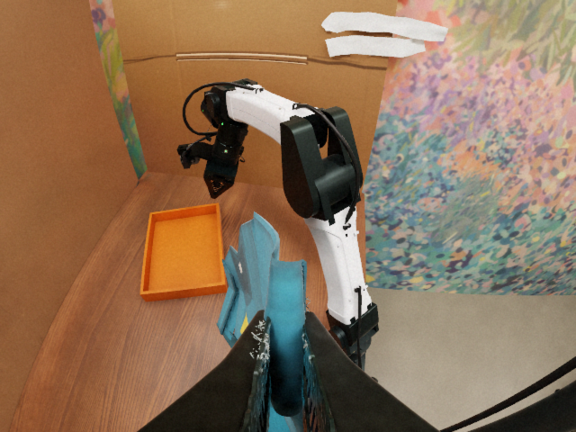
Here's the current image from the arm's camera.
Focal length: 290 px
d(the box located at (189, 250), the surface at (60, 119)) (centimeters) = 50.3
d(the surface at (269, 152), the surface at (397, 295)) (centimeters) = 110.5
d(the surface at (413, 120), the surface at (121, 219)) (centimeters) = 98.6
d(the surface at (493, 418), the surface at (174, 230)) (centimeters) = 168.9
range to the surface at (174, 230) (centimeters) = 81.3
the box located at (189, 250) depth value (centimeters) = 76.5
